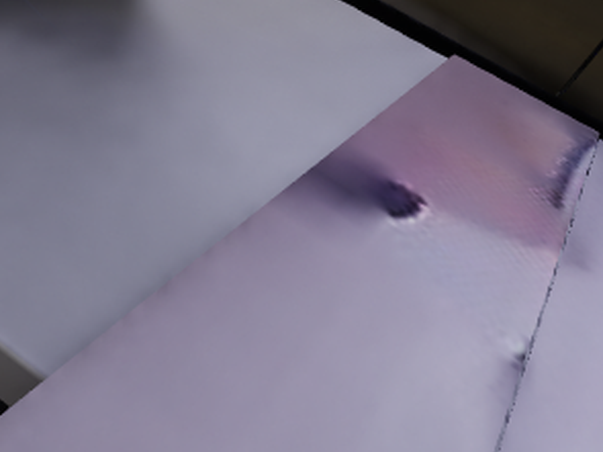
The depth of point x=217, y=39 is 278 mm.
From the lens, point x=172, y=223 is about 180 mm away.
Of point x=232, y=336 and point x=418, y=178, the one farther from the camera is point x=418, y=178.
